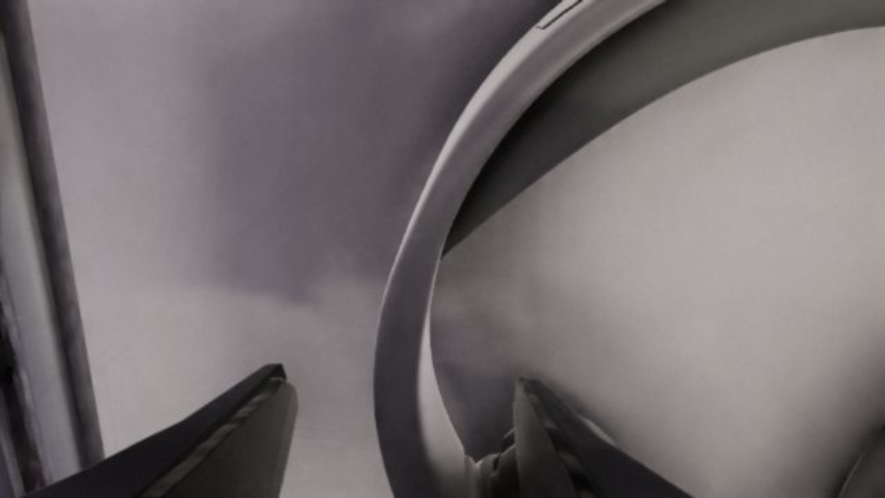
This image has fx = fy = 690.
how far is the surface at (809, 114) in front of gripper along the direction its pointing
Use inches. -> About 1.7 inches, forward only.
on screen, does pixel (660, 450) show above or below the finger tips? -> Pixel (660, 450) appears below the finger tips in the photo.
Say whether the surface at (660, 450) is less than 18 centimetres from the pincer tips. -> yes
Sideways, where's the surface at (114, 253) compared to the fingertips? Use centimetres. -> It comes to 7.0 centimetres left.
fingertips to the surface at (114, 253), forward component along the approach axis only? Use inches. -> 1.1 inches in the pointing direction.
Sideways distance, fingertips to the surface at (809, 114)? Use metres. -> Probably 0.087 metres right.
